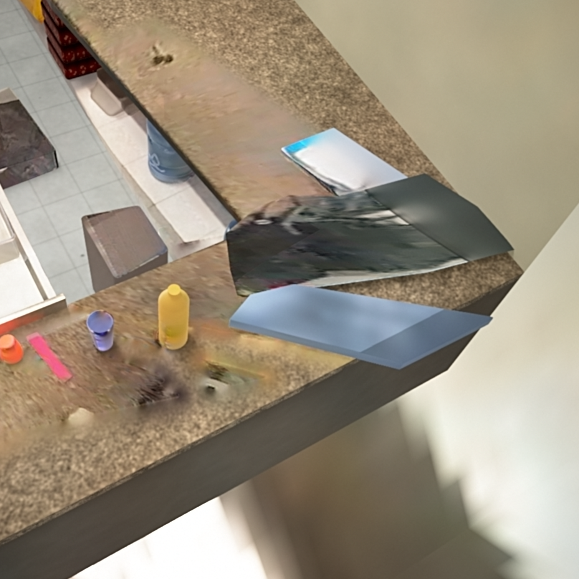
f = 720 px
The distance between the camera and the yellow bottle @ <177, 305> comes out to 2.17 metres.
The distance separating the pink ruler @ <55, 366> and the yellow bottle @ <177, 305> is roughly 0.47 metres.
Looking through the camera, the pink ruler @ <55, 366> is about 2.29 metres away.
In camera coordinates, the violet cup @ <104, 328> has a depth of 2.34 metres.
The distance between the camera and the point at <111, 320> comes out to 2.28 metres.
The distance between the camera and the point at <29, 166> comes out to 3.67 metres.
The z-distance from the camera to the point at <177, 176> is 3.70 metres.
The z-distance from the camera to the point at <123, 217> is 3.04 metres.
